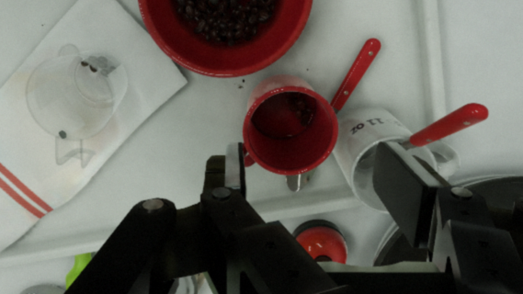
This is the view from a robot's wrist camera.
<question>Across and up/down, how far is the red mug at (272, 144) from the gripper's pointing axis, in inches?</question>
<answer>The in-plane displacement from the gripper axis to the red mug at (272, 144) amounts to 0.7 inches to the right and 4.3 inches down.</answer>
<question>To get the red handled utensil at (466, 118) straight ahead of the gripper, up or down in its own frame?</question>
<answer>You'd move down.</answer>
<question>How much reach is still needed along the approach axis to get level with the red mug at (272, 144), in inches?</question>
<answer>10.7 inches or so.</answer>
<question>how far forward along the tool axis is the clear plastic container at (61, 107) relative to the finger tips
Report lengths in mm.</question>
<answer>About 258 millimeters along the axis.</answer>
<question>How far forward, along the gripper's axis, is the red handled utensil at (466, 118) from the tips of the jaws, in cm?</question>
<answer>Around 12.1 centimeters forward.</answer>
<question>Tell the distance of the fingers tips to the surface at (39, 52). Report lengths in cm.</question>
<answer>roughly 38.3 centimeters</answer>
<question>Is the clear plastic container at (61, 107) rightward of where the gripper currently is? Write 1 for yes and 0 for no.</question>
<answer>0</answer>
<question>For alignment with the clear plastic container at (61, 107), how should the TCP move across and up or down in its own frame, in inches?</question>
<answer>Move the gripper 8.1 inches to the left and 2.3 inches down.</answer>
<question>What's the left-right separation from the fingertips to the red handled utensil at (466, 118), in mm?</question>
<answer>Something like 137 millimeters to the right.</answer>
